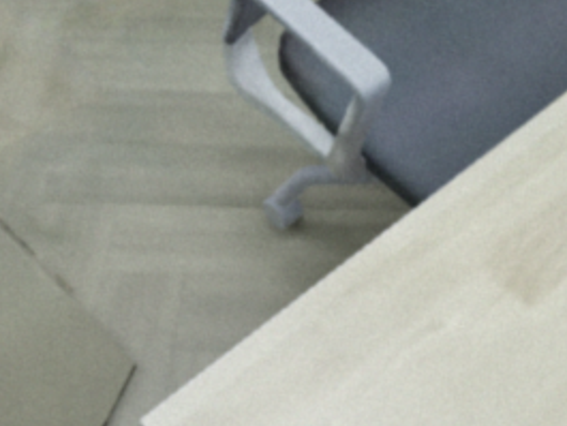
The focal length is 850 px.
Compare the depth of the spot at pixel (488, 82) and the spot at pixel (407, 358). Which is farther?
Answer:
The spot at pixel (488, 82) is the farther one.
The spot at pixel (281, 18) vs the spot at pixel (191, 210): is the first one farther from the camera? (Y/N)
Answer:
N.
please estimate depth for the spot at pixel (253, 208)
Measure in metres.
Answer:
About 1.53 m from the camera.
Compare the spot at pixel (259, 116) with the spot at pixel (371, 407): which one is closer to the camera?
Answer:
It's the spot at pixel (371, 407).
